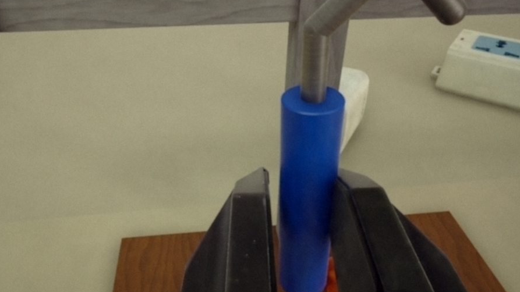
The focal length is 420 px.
How far is the power strip at 496,77 from the end of the gripper fingers? No need to be exact. Say it as you would aloud. Twenty-five centimetres
